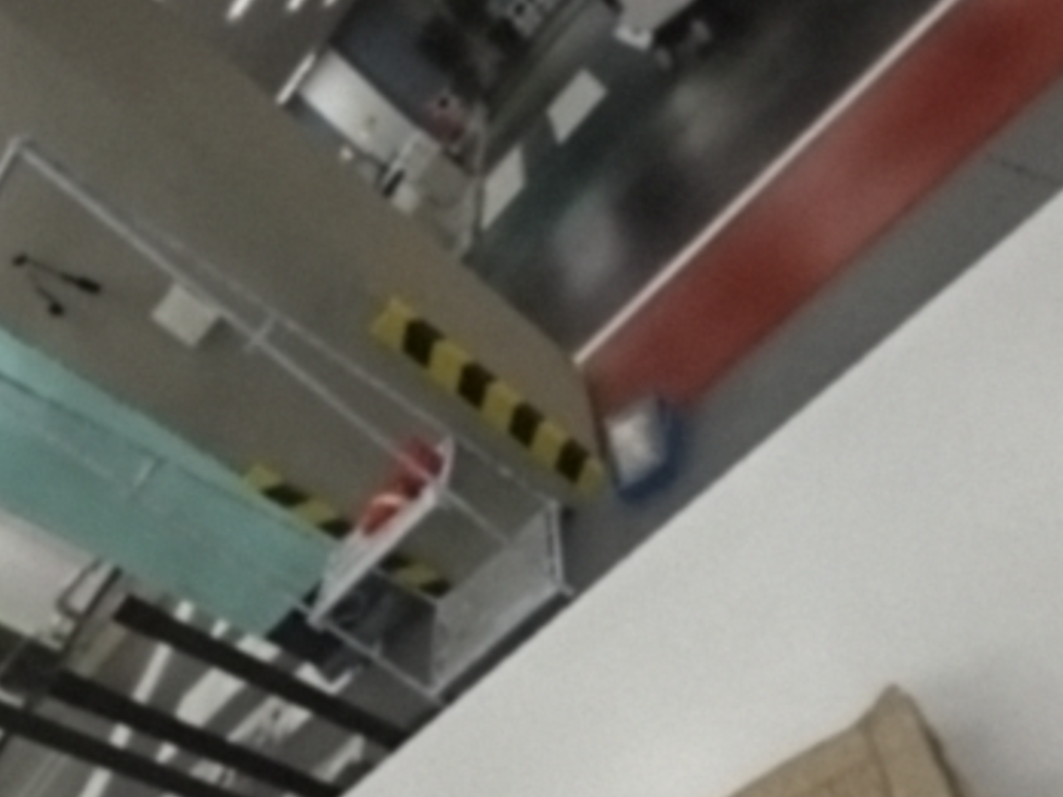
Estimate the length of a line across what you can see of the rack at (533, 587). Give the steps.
Real size ≈ 58.0 cm
Edge pixels: (184, 531), (315, 339)
Size in the image = √((315 - 184)² + (531 - 339)²) = 232 px
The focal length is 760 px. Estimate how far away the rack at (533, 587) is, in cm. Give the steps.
Distance = focal length × real size / size in the image = 760 × 58.0 / 232 = 190.0 cm
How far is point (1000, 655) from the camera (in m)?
0.283
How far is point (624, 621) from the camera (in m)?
0.464
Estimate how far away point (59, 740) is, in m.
1.606
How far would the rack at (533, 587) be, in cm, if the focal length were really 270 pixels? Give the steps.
Distance = focal length × real size / size in the image = 270 × 58.0 / 232 = 67.5 cm
